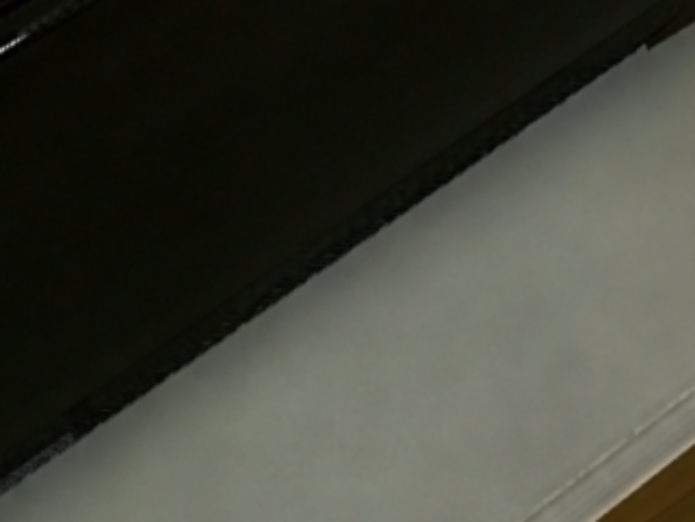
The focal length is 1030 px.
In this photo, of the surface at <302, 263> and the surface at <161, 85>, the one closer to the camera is the surface at <161, 85>.
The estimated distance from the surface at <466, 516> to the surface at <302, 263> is seven centimetres.
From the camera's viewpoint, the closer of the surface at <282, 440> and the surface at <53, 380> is the surface at <53, 380>.
